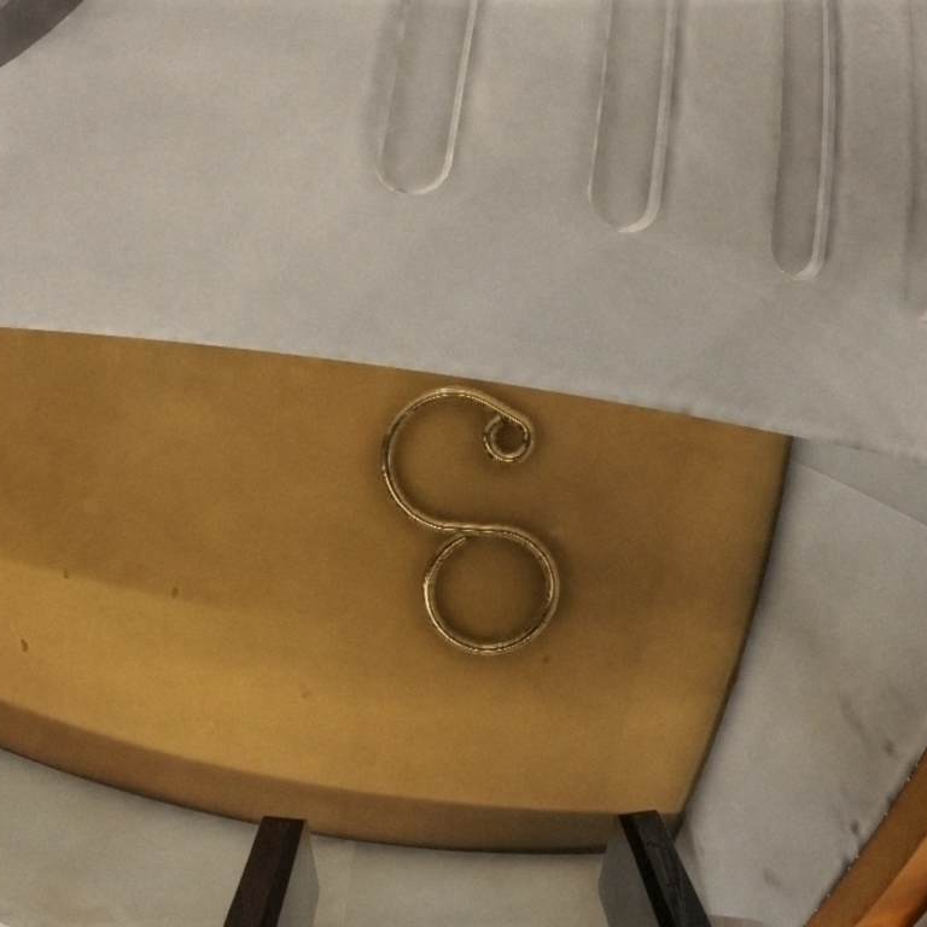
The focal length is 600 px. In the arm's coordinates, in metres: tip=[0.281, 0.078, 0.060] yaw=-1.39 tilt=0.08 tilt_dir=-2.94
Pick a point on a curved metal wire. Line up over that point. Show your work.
Curved metal wire: at (547, 611)
Where the gripper would land: (451, 651)
Offset right in the picture ≈ 0.025 m
Offset up in the picture ≈ 0.013 m
Picture right, in the arm's axes = (cos(yaw), sin(yaw)) = (cos(-1.39), sin(-1.39)) = (0.180, -0.984)
Picture up, in the arm's axes = (-sin(yaw), cos(yaw)) = (0.984, 0.180)
Move = offset right × picture right + offset up × picture up = 0.025 × (0.180, -0.984) + 0.013 × (0.984, 0.180) = (0.017, -0.022) m
Target = tip + move = (0.281, 0.078) + (0.017, -0.022) = (0.298, 0.056) m
Length of the move = √(0.017² + (-0.022)²) = 0.028 m
Already lined up (within 0.02 m)? 0.028 ≥ 0.02, so no
